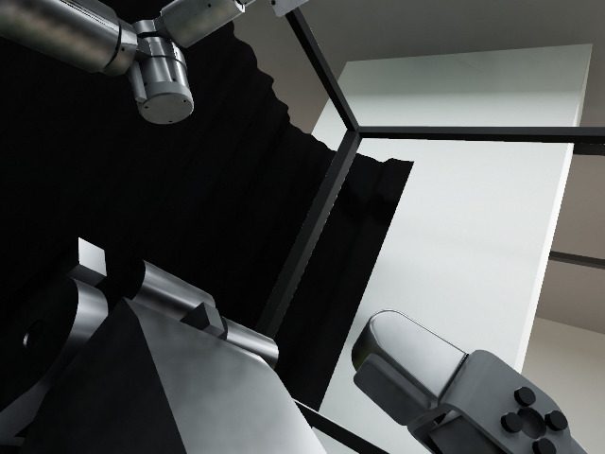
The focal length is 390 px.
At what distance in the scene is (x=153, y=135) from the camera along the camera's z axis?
4.313 ft

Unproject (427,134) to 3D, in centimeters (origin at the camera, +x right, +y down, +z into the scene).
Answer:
(49.7, -36.6, 156.7)

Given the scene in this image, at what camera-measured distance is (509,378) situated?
9.0 cm

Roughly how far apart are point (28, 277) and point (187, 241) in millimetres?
551

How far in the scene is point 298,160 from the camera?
1.916 m

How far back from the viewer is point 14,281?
3.479ft

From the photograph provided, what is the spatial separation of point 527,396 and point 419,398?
0.90 inches

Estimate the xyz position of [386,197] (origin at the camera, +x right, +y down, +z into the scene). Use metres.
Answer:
(0.377, -0.134, 1.776)

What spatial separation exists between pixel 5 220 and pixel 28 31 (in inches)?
34.60

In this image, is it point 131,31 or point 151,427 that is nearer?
point 151,427

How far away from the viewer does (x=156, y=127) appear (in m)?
1.312

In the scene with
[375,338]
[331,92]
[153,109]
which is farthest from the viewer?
[331,92]

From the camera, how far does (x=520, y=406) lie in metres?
0.087

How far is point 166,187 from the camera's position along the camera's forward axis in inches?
53.31

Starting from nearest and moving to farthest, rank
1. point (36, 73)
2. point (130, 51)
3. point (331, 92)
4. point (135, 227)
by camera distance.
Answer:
point (130, 51) < point (36, 73) < point (135, 227) < point (331, 92)

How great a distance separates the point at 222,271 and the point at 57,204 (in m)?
0.730

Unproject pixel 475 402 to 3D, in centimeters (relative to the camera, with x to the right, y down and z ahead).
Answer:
(3.8, 3.8, 8.6)

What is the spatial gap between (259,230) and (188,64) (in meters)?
0.750

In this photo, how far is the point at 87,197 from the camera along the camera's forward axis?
1171 millimetres

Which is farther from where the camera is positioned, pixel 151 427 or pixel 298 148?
pixel 298 148

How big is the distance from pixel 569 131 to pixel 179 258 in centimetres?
143.1

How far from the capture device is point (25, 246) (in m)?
1.079

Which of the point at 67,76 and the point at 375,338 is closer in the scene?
the point at 375,338
